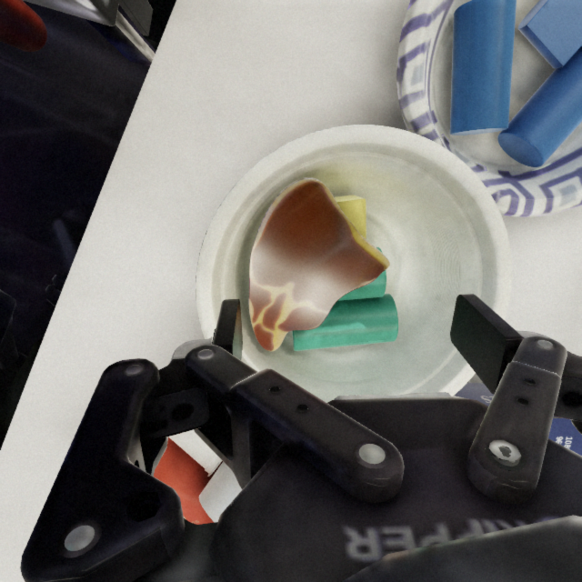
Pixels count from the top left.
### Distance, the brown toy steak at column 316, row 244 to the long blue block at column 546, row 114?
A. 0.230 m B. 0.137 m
B

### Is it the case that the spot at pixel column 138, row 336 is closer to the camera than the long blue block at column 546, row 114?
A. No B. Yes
A

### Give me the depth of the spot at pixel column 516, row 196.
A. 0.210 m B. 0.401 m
A

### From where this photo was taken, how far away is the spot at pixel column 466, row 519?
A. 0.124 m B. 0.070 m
B

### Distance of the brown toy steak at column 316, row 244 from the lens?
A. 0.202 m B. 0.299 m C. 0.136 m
A

